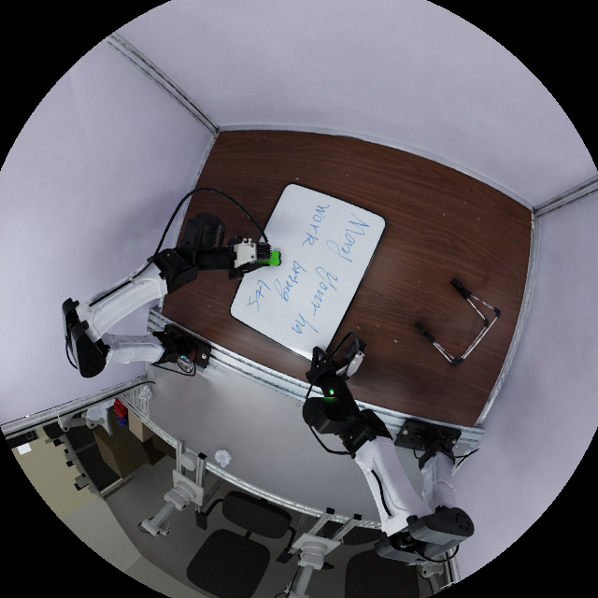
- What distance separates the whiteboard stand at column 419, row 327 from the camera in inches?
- The estimated depth of the whiteboard stand at column 419, row 327 from the camera is 18.8 inches.
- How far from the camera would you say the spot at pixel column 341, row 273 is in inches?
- From the look of it, the spot at pixel column 341, row 273 is 21.3 inches from the camera.
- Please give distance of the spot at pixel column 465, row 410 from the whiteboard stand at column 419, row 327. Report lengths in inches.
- The estimated distance from the whiteboard stand at column 419, row 327 to the spot at pixel column 465, row 410 is 12.6 inches.
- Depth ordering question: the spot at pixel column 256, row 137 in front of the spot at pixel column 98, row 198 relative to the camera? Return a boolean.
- False
